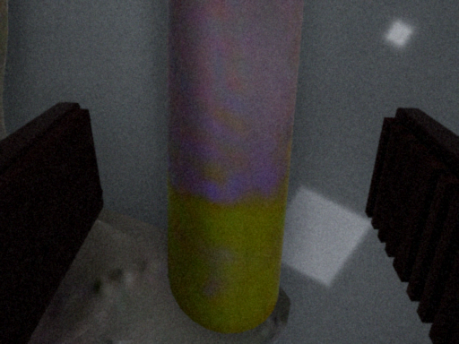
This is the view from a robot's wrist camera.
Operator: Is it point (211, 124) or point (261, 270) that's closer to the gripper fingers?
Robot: point (211, 124)
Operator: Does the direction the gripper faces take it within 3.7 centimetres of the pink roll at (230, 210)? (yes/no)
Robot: yes
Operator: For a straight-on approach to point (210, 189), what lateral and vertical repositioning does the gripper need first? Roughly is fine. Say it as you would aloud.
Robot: left: one centimetre; down: one centimetre
